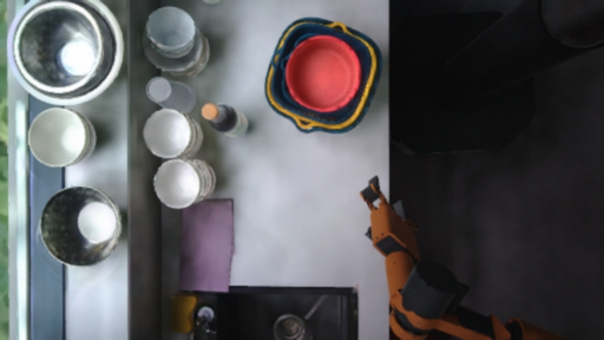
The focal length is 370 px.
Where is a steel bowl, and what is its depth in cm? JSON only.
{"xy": [53, 220], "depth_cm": 77.4}
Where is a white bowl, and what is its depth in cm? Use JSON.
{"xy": [67, 136], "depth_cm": 78.1}
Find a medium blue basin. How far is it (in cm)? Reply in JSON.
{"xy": [306, 27], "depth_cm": 85.1}
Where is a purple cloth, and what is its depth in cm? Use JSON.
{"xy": [197, 260], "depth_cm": 97.4}
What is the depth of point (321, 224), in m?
0.963
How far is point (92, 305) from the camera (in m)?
0.808
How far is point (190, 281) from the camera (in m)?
0.975
